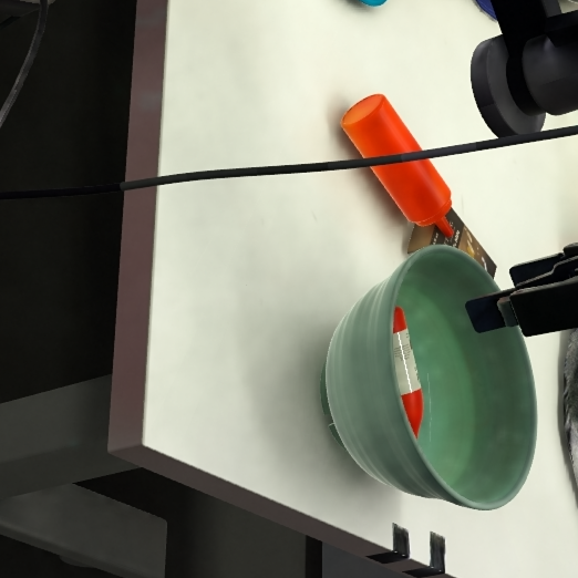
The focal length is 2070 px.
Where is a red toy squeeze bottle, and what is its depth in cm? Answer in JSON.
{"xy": [427, 204], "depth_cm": 140.0}
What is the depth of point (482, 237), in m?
1.514
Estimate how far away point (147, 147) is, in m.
1.236
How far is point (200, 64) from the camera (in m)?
1.283
